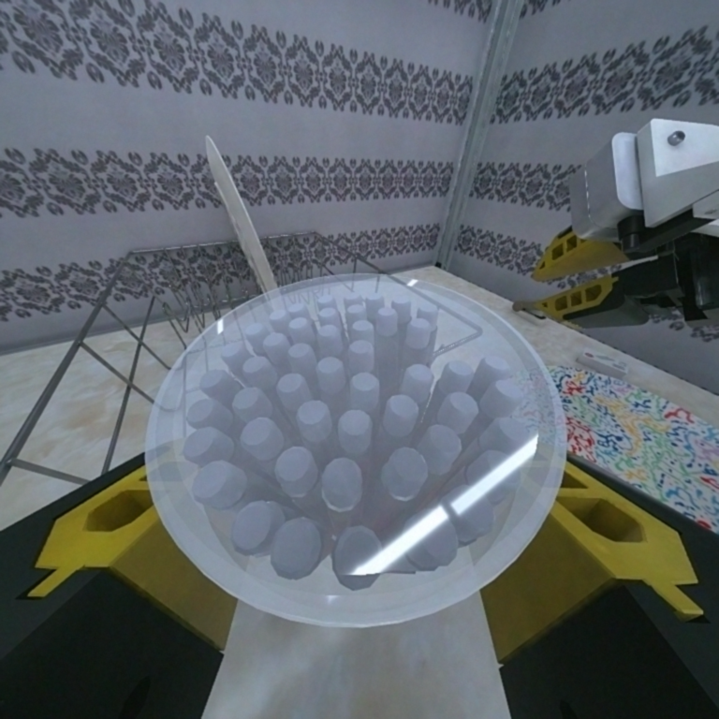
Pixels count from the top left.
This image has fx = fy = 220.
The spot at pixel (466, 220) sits 624 mm from the camera.
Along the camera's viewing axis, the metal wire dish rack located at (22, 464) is 124 mm out.
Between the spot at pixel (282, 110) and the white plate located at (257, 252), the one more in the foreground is the white plate located at (257, 252).
